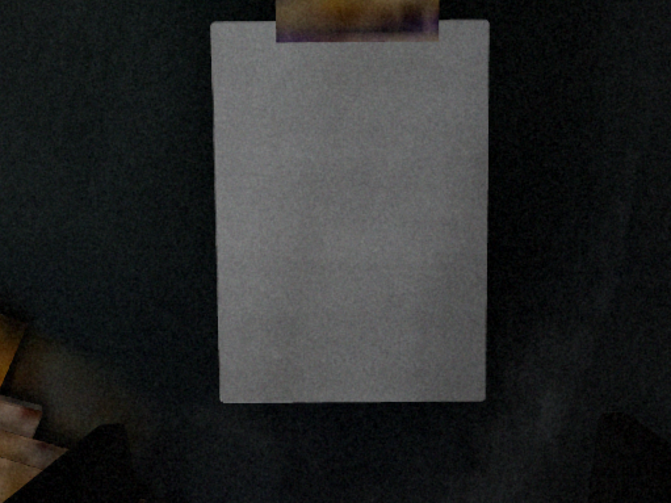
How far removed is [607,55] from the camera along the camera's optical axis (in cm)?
14.5

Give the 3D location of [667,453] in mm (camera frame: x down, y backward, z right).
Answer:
(21, -97, 34)

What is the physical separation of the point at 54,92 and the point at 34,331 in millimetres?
37

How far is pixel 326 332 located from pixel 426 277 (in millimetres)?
18

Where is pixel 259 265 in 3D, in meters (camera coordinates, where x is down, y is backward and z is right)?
(0.002, -0.148, -0.012)

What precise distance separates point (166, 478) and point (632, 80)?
96mm

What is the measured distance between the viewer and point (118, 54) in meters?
0.147

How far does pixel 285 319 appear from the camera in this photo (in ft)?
0.488

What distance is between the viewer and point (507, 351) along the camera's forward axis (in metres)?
0.151

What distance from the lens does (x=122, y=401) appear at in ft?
0.505

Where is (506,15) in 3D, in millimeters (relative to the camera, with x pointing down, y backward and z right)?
(-36, -145, 26)

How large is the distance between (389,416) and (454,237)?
0.031 metres

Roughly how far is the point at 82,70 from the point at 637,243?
0.089 metres

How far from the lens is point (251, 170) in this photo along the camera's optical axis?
146 millimetres

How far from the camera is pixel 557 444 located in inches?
6.02

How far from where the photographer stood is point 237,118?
0.145 metres

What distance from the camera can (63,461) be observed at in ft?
0.328

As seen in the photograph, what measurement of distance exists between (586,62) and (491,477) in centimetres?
6.6
